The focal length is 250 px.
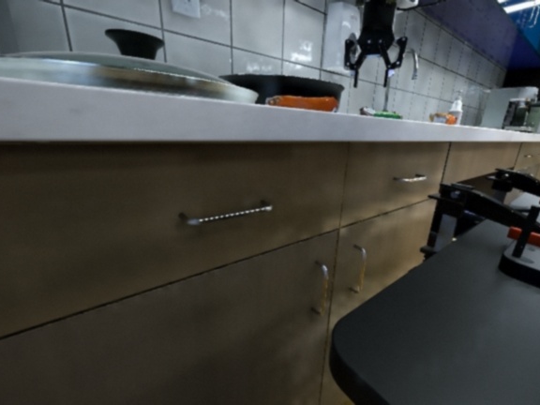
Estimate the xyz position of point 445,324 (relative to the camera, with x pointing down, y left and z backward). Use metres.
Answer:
(0.065, -0.094, -0.121)

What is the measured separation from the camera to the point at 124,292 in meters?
0.28

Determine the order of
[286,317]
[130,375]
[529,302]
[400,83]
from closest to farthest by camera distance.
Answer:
[529,302], [130,375], [286,317], [400,83]

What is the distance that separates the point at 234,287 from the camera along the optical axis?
0.35 metres

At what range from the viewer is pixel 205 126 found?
0.24 meters

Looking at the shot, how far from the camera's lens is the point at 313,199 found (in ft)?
1.28

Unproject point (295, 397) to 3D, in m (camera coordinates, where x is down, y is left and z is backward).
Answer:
(0.408, -0.060, -0.523)

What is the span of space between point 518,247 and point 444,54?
2016 mm

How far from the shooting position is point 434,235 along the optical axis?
2.579 ft

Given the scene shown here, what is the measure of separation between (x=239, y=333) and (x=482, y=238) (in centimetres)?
34.0

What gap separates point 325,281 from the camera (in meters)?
0.42

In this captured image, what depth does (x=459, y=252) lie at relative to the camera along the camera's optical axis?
19.2cm

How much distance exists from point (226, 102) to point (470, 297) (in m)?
0.25

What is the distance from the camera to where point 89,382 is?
287mm

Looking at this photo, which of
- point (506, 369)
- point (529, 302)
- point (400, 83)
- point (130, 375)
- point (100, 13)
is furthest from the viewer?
point (400, 83)

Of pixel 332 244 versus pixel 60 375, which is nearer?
pixel 60 375

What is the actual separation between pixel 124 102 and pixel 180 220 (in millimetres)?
126

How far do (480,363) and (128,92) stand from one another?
275mm

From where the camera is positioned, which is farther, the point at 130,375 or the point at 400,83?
the point at 400,83

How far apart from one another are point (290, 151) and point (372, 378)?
282 millimetres

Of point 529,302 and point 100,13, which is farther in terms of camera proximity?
point 100,13

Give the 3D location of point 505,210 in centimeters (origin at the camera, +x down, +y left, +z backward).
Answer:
(0.7, -20.7, -19.2)

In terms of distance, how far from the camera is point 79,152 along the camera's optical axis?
229 millimetres
